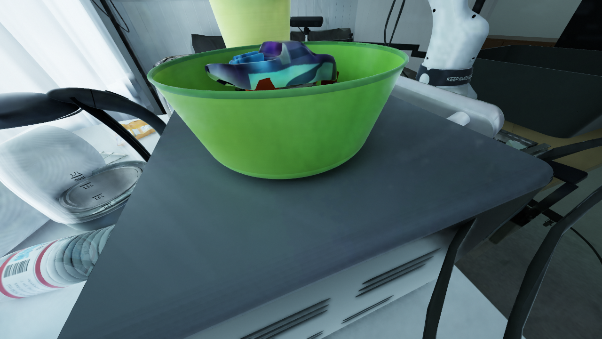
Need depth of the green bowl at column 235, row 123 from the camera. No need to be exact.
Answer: Approximately 6 centimetres.
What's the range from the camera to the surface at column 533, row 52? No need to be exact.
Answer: Approximately 74 centimetres.
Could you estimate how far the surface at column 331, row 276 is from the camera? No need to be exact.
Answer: Roughly 6 centimetres.
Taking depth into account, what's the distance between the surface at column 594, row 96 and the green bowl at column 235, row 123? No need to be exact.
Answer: Best guess: 86 centimetres.
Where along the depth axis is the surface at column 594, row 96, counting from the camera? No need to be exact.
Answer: Looks like 44 centimetres.
